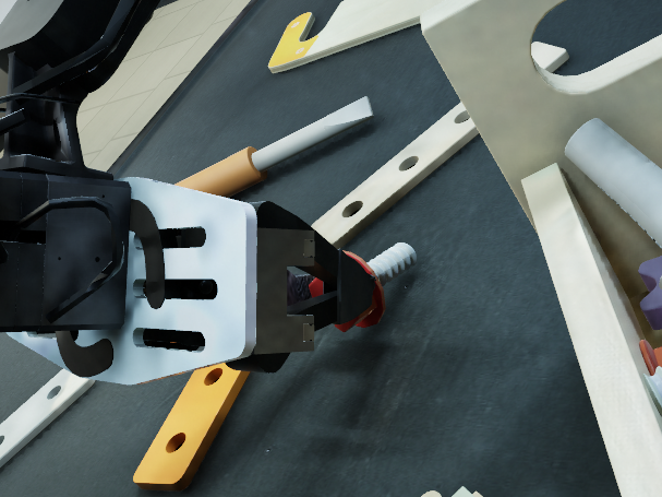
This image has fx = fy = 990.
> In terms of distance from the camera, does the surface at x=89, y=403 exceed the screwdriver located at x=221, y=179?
No
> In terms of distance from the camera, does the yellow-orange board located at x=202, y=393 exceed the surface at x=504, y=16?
Yes
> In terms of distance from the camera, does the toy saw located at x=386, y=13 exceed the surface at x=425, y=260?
Yes
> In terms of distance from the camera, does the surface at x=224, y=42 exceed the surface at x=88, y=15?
Yes
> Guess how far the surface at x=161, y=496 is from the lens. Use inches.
Roughly 15.9 inches
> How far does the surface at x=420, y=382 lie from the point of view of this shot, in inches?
Roughly 14.5 inches
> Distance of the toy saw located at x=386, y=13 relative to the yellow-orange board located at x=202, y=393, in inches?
Roughly 12.7 inches
